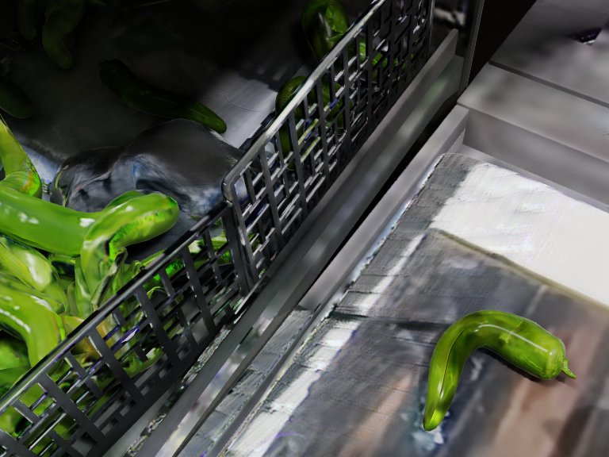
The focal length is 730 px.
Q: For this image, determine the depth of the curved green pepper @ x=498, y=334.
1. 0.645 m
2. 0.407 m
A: 1
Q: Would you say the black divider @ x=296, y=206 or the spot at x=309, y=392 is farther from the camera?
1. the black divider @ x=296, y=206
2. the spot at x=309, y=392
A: 1
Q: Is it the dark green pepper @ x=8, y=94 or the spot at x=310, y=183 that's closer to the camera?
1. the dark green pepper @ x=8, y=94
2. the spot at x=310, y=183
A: 2
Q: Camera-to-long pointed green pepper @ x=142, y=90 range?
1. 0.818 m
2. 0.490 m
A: 1
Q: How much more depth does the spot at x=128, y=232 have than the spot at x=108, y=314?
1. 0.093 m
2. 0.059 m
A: 1
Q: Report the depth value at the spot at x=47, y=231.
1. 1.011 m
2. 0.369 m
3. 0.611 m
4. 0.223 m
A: 3
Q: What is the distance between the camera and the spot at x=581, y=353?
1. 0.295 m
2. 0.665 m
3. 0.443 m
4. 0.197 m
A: 2
